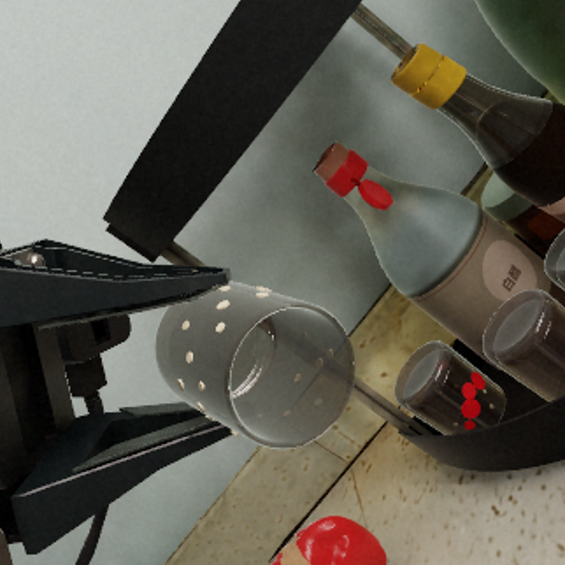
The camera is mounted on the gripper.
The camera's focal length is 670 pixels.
[request] Estimate the small glass @ (220, 371)'s real width, not how big it looks in the image. Report lengths in mm.
[reply] 41
[request] Please report the distance between the lens and the small glass @ (220, 371). Report lengths in mm.
[reply] 185
